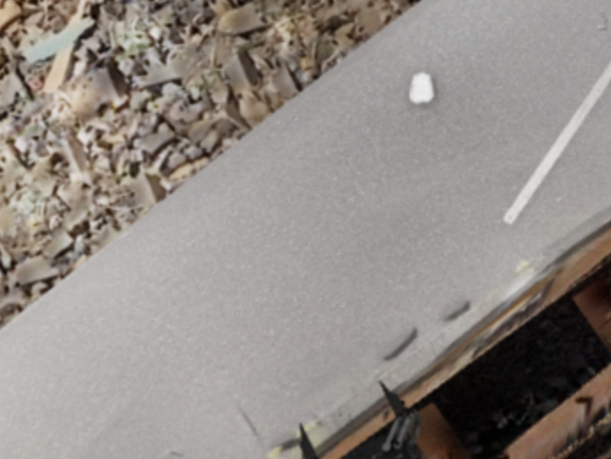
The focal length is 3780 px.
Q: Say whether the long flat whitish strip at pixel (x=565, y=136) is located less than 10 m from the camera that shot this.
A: yep
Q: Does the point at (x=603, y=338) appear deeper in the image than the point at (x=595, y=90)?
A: yep
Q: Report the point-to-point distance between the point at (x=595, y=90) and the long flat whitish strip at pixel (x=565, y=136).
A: 0.07 m
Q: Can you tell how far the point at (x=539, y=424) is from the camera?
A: 5.03 m
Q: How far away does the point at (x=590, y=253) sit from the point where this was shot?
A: 4.53 m
